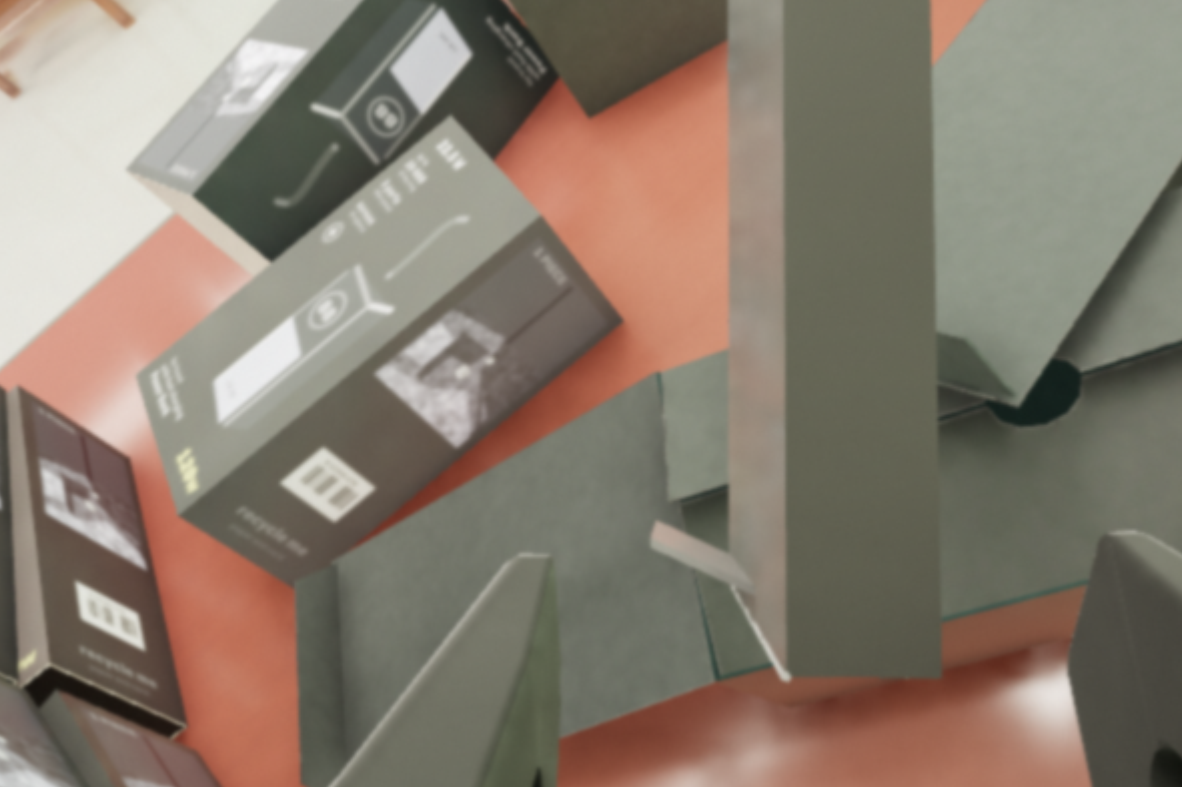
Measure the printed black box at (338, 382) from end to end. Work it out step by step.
Physical size ~ 17.7 cm
Edge pixels: (178, 515), (540, 216)
Size in the image = sqrt((540 - 178)**2 + (515 - 216)**2) = 470 px
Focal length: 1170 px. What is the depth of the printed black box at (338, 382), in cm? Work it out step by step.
Distance from the camera = focal length * physical size / size in the image = 1170 * 17.7 / 470 = 44.1 cm
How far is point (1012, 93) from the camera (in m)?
0.351
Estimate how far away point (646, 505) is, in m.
0.341
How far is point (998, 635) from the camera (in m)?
0.319
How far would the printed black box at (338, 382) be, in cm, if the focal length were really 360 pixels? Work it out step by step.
Distance from the camera = focal length * physical size / size in the image = 360 * 17.7 / 470 = 13.6 cm
